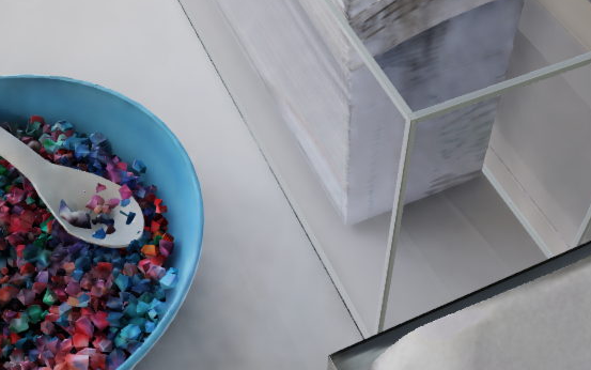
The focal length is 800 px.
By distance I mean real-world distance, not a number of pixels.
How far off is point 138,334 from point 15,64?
22.7 cm

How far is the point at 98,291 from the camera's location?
1.068 feet

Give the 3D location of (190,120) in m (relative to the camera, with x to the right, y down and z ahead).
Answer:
(-0.058, -0.036, 0.443)

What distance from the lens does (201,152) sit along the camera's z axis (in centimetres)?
42.9

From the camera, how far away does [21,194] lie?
35.3 centimetres

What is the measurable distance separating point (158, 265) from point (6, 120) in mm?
111

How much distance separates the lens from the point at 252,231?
15.64 inches

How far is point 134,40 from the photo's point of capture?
0.484m

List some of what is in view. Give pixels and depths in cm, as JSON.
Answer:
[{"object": "spoon", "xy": [51, 178], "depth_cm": 35.1}]

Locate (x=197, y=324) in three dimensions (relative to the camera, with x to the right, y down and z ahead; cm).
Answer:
(-4.5, 6.4, 36.6)

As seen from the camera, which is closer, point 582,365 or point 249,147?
point 582,365

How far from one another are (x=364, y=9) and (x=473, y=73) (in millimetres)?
92

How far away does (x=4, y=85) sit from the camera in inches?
14.68

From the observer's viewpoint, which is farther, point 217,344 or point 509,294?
point 217,344

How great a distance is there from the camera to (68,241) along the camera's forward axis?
1.123 ft

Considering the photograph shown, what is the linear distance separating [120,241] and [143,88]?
0.141m

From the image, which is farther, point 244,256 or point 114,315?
point 244,256

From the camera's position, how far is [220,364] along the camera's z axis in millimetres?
354
